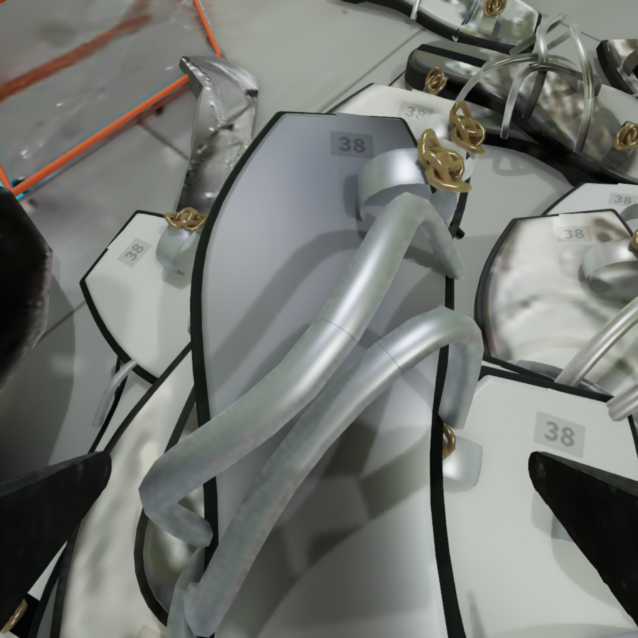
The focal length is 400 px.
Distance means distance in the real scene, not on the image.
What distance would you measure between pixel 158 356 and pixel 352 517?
0.15 meters

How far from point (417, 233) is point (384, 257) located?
0.07 meters

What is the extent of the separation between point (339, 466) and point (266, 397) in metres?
0.05

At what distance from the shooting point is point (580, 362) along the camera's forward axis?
0.17 meters

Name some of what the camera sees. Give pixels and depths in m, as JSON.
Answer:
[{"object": "sandal", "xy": [509, 133], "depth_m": 0.347}]

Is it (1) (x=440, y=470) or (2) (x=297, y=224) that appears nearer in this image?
(1) (x=440, y=470)

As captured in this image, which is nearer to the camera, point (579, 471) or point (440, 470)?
point (579, 471)

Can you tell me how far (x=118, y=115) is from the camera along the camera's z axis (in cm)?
37.1

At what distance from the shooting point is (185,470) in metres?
0.07

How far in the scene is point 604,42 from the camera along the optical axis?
39.6 cm

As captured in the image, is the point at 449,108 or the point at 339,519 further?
the point at 449,108

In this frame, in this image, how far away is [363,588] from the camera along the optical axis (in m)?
0.09

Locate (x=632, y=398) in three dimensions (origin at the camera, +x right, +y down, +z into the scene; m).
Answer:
(0.116, 0.029, 0.148)

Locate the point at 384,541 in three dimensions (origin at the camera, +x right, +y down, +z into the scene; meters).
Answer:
(0.016, 0.053, 0.095)

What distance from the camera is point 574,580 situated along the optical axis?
12.9 centimetres

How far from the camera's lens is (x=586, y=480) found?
7.1 centimetres

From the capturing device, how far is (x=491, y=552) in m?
0.13

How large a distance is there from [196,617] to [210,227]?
10.6 cm
